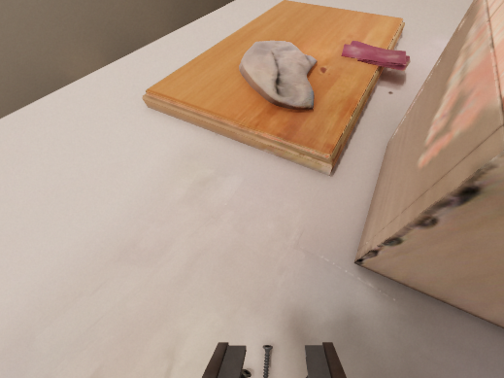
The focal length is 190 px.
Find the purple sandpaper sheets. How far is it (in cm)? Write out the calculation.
Location: (386, 59)
Edge pixels: (343, 48), (410, 62)
Size in pixels = √((410 − 343)² + (62 − 48)²) = 68 px
Physical size ≈ 10.6 cm
Distance = focal length × physical size ÷ size in pixels = 190 × 10.6 ÷ 68 = 29.6 cm
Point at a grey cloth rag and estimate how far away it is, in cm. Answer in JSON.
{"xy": [281, 83], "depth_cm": 24.9}
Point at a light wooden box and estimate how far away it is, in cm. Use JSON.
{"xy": [483, 197], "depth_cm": 6.7}
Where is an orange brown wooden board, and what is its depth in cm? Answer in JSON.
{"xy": [256, 121], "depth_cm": 22.9}
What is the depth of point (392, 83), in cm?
31.2
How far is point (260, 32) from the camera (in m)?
0.36
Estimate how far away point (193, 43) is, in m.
0.39
